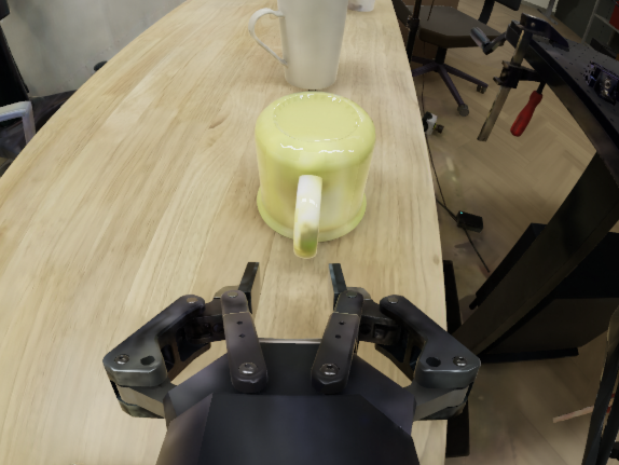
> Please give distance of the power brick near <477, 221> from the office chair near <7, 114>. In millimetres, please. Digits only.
1408
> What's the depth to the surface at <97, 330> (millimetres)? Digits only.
217
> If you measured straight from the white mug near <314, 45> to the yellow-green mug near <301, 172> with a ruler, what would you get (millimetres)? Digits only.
224
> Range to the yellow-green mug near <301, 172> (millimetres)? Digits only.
214
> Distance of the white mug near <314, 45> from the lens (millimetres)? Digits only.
353
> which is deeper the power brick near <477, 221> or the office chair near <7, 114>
power brick
